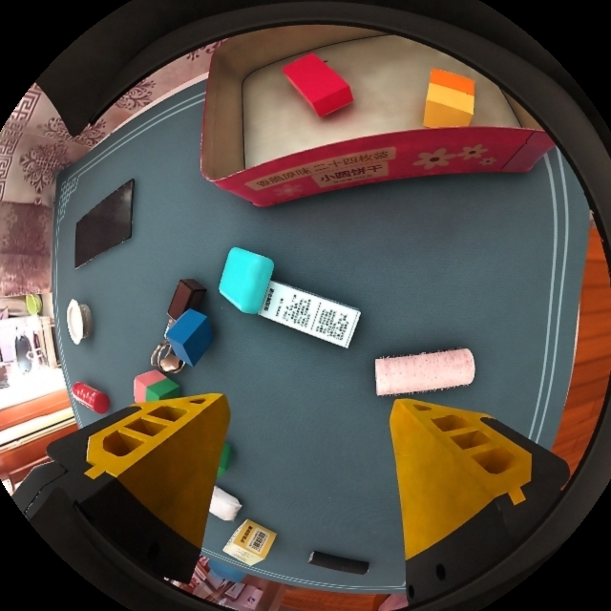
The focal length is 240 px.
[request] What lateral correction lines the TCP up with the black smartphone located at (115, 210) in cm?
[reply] Left: 25.4 cm.
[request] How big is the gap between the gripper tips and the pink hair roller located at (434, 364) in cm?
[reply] 9.9 cm.
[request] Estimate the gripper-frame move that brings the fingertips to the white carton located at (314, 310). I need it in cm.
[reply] Right: 0.1 cm, up: 1.1 cm and forward: 7.8 cm.
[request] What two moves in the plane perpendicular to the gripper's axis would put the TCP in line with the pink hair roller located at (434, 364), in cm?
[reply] Right: 8.2 cm and down: 1.6 cm.
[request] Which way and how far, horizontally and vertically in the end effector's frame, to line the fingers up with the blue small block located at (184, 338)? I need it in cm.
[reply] Left: 9.5 cm and down: 1.2 cm.
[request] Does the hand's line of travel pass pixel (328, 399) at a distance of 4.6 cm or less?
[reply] No.
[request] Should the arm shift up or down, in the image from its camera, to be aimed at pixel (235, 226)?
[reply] Up.
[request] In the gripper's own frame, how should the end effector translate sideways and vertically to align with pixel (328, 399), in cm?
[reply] Right: 1.4 cm and down: 6.6 cm.
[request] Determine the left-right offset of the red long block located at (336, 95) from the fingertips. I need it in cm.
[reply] Right: 1.7 cm.
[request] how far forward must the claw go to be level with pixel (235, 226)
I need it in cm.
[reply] 13.1 cm.
